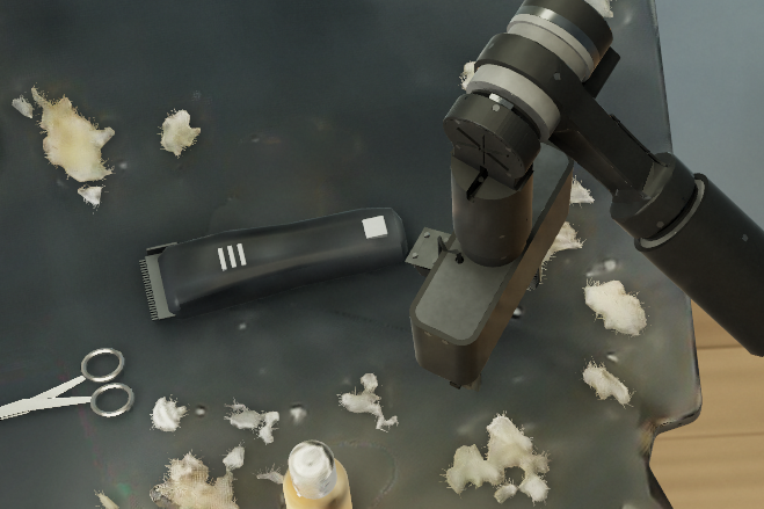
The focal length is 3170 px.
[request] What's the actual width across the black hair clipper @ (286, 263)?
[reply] 0.04m
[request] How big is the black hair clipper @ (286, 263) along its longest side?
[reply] 0.18m
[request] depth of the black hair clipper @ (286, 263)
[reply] 2.11m
